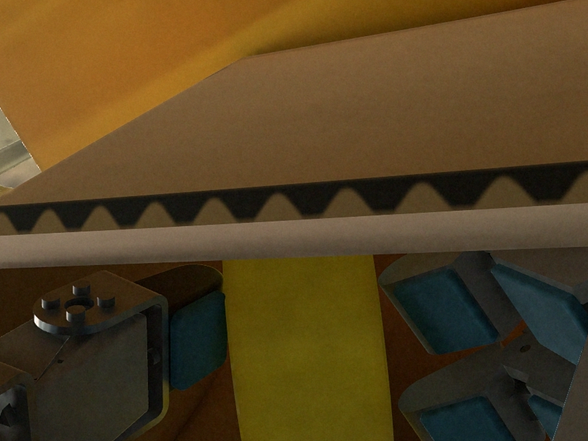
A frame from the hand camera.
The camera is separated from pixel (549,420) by 0.153 m.
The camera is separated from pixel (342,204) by 0.056 m.
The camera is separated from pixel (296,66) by 0.286 m.
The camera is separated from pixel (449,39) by 0.265 m.
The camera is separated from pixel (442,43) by 0.259 m.
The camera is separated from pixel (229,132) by 0.207 m.
